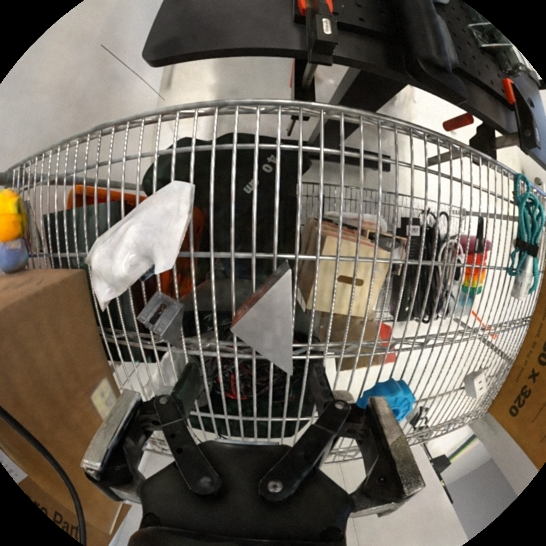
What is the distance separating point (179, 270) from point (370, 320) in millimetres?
474

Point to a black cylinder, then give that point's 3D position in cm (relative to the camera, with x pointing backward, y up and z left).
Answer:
(435, 71), at (-9.1, 15.0, -12.1)

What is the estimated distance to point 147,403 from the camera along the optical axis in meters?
0.102

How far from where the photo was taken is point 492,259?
0.931 metres

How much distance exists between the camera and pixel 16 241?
16.8 cm

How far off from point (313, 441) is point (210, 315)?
0.369 meters

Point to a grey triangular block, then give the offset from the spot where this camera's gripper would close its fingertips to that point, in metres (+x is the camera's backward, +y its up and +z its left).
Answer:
[266, 330], offset (-0.031, 0.018, -0.007)

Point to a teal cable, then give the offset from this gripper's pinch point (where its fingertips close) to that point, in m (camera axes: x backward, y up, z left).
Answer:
(524, 282), offset (-0.026, 0.053, -0.373)

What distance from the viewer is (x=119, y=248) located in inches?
6.04

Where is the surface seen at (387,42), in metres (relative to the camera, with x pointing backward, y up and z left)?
(-0.119, 0.222, -0.110)

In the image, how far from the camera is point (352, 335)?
0.462 meters

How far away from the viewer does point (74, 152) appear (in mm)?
378

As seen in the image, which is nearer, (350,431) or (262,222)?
(350,431)

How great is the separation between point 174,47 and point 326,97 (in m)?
0.873

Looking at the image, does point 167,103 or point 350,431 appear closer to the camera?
point 350,431

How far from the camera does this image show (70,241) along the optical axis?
27.8cm

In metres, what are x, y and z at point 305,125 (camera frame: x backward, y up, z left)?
(-0.779, 0.590, -0.129)

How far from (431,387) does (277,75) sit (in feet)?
6.473

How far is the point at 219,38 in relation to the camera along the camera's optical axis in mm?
121

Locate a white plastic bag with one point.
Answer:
(117, 253)

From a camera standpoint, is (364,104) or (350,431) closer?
(350,431)
